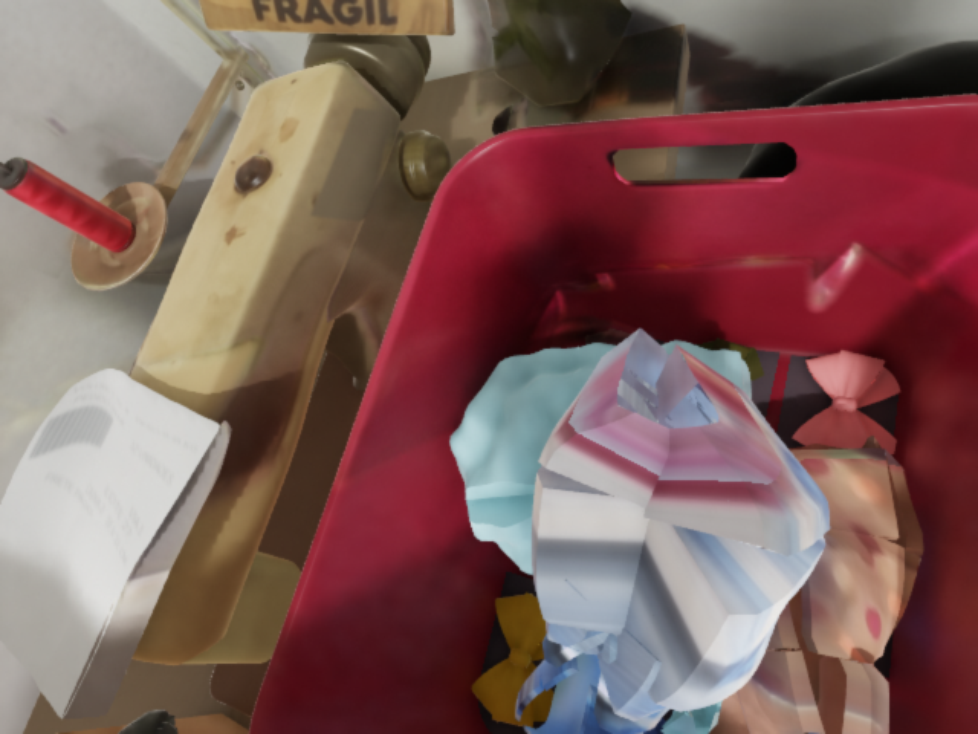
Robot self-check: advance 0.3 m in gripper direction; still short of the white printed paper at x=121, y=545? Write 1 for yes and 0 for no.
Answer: 0
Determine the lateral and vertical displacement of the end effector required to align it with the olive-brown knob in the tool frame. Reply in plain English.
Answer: Needs 0.063 m left and 0.076 m up to point at the olive-brown knob.
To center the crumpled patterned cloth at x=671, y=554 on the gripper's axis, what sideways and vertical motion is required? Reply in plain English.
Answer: In the gripper's frame, pointing the fingers straight at the crumpled patterned cloth at x=671, y=554 calls for a shift of 0.062 m right and 0.053 m down.
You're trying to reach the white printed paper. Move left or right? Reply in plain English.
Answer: Left, I think.
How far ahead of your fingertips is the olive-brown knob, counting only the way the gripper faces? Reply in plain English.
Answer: That'd be 0.385 m.
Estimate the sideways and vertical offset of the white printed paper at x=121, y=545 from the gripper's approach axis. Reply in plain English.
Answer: To line the gripper up with the white printed paper at x=121, y=545 in its own frame, it should move 0.172 m left and 0.087 m down.
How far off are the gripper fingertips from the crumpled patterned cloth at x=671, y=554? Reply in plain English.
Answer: Approximately 0.144 m.
